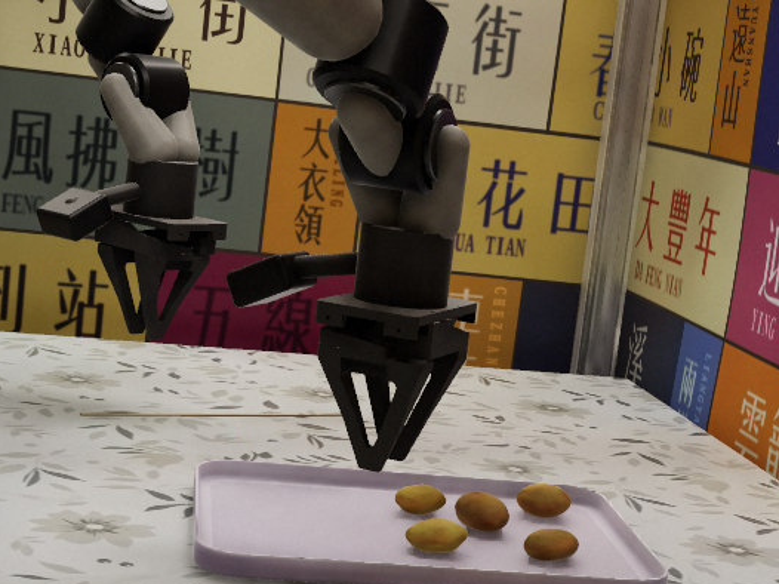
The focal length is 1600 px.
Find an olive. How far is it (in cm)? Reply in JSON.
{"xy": [418, 494], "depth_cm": 112.5}
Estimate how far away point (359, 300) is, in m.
0.949
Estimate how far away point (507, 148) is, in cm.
178.5
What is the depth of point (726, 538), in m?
1.182
